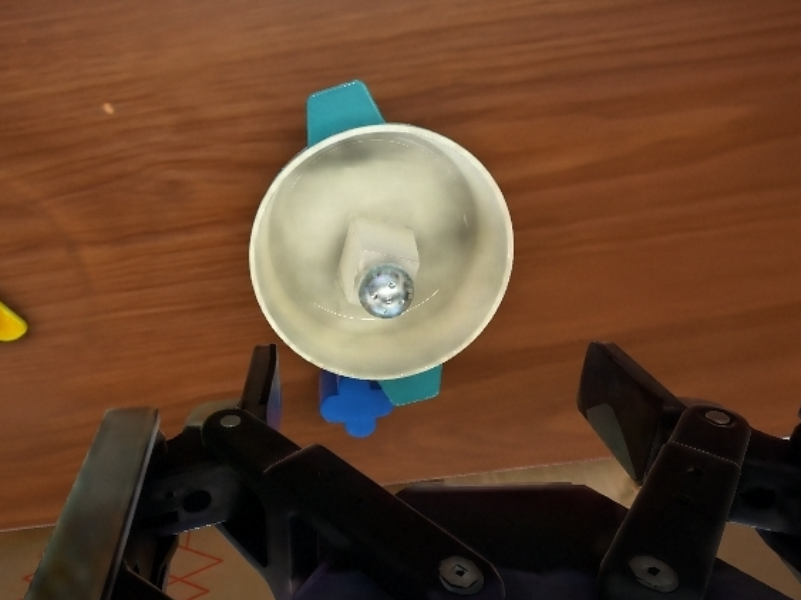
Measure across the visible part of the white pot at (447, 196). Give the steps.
Physical span ~ 12.5 cm
Edge pixels: (303, 357), (446, 136)
Apparent span = sqrt((446 - 303)**2 + (357 - 136)**2) = 263 px
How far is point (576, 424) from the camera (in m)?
0.373
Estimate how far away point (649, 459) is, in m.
0.127
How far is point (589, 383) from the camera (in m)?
0.156
